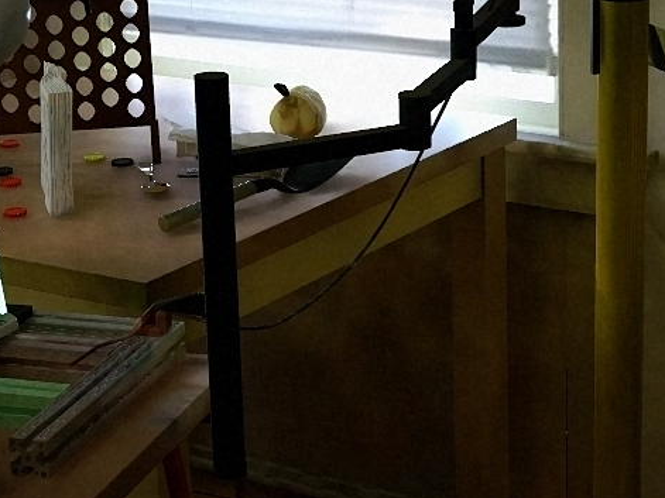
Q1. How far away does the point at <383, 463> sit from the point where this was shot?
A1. 3.39 metres

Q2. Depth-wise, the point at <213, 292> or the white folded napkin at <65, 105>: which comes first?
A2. the point at <213, 292>

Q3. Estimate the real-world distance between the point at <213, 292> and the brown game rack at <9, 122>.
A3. 1.12 metres

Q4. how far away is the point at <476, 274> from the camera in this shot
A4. 3.01 metres

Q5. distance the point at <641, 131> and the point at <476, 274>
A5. 0.60 metres

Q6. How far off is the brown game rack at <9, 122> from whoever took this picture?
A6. 2.80 metres

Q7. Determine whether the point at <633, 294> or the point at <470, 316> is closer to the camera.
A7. the point at <633, 294>

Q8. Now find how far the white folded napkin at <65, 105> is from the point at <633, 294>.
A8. 0.76 metres

